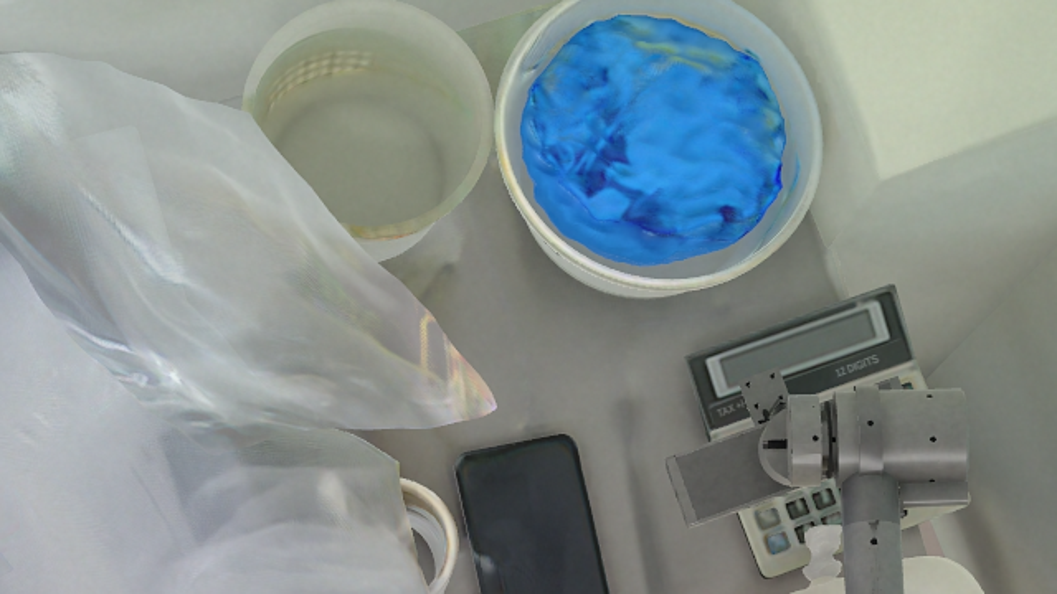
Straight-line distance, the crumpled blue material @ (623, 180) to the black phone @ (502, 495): 0.22 m.
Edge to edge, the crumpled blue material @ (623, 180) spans 0.17 m.
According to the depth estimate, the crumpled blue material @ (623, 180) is 1.96 m from the camera.
